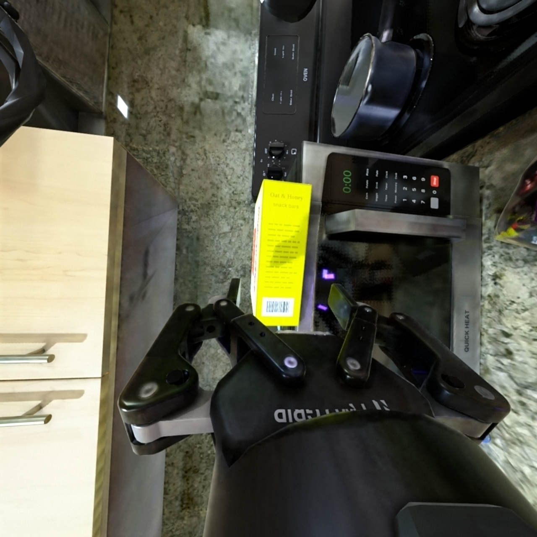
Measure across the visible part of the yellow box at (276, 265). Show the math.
Actual size ≈ 15.3 cm
Edge pixels: (271, 325), (285, 181)
Size in the image = √((285 - 271)² + (325 - 181)²) = 145 px
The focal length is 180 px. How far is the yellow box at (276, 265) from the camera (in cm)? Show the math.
Distance from the camera = focal length · actual size / size in the image = 180 · 15.3 / 145 = 19.0 cm
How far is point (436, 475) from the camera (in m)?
0.029
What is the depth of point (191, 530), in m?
0.605
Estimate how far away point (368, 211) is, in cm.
19.8
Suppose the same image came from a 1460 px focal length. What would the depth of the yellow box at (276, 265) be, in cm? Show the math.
Distance from the camera = focal length · actual size / size in the image = 1460 · 15.3 / 145 = 154.1 cm
